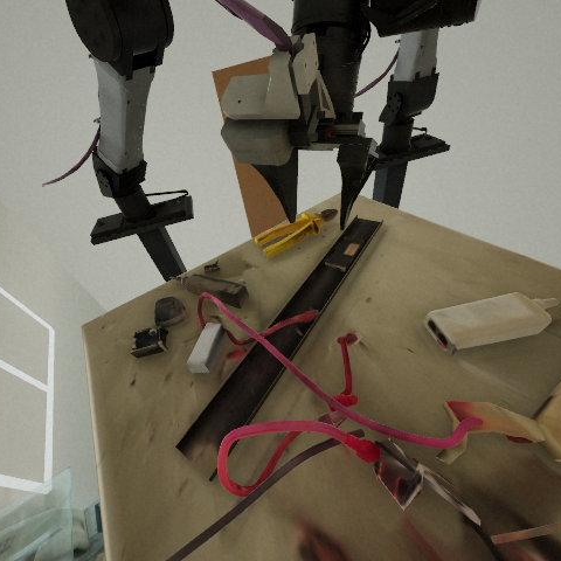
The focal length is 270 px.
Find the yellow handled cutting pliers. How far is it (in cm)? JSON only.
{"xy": [299, 224], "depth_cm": 47.5}
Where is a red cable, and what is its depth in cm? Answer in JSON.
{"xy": [334, 401], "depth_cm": 21.8}
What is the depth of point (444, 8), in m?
0.164
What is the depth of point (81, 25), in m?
0.287
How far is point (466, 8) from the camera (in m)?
0.161
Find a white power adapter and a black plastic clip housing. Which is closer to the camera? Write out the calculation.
White power adapter: at (484, 314), depth ≈ 27.0 cm
Black plastic clip housing: at (146, 343), depth ≈ 34.5 cm
Depths: 27.0 < 34.5
Closer to the camera: white power adapter
